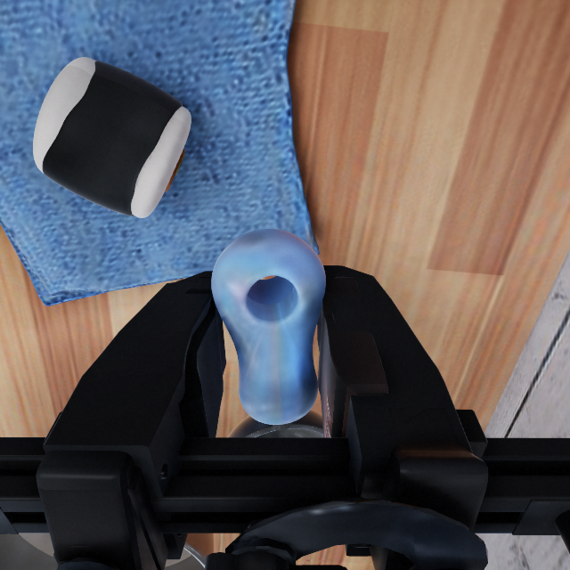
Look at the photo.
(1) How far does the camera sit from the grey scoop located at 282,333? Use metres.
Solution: The depth is 0.087 m.
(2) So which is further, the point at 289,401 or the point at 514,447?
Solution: The point at 289,401 is further away.
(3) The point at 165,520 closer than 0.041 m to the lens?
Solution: nope
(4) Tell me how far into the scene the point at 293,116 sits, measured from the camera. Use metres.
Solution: 0.140 m, roughly.
